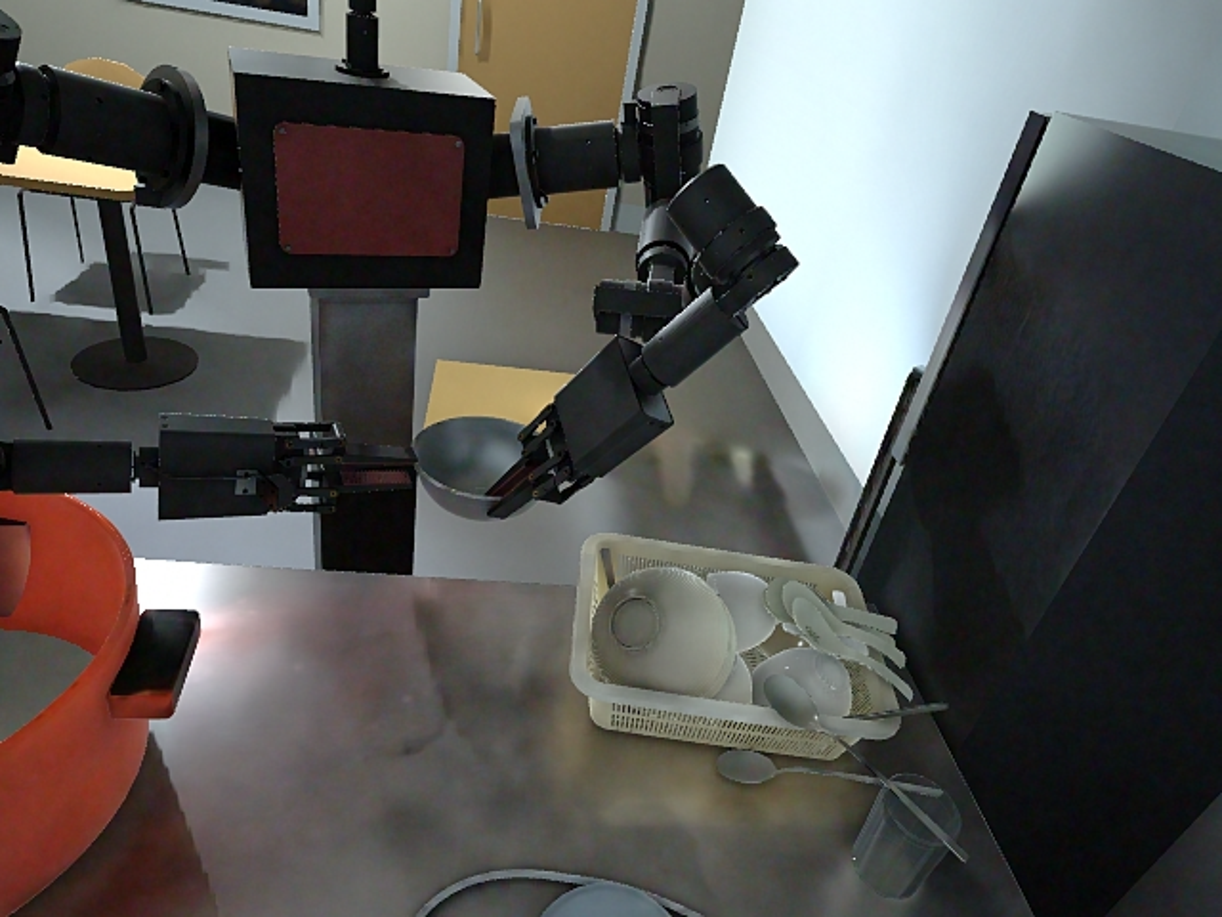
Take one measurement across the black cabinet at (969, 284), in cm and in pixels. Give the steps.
Actual span ≈ 48.6 cm
Opposite edges: (896, 460), (1041, 113)
Span in pixels = √((1041 − 896)² + (460 − 113)²) = 376 px
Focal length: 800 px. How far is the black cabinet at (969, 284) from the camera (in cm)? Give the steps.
Depth = focal length × actual span ÷ span in pixels = 800 × 48.6 ÷ 376 = 103.4 cm
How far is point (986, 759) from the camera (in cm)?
102.9
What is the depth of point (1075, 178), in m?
0.872
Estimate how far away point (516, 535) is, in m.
2.437
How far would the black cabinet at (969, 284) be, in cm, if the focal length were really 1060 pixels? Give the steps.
Depth = focal length × actual span ÷ span in pixels = 1060 × 48.6 ÷ 376 = 137.0 cm
